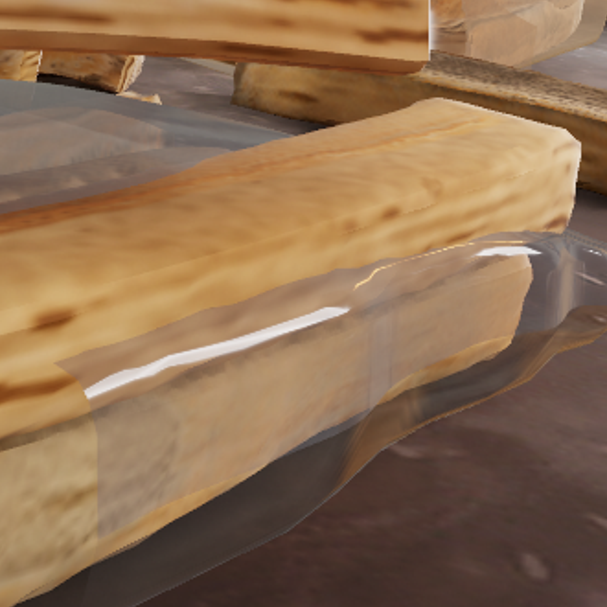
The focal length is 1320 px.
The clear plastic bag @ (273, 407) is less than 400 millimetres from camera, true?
yes

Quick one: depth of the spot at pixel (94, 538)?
169 millimetres

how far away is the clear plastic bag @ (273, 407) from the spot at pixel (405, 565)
36 millimetres

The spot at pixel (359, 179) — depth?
207 millimetres

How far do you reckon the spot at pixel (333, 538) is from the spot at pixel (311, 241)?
44 millimetres

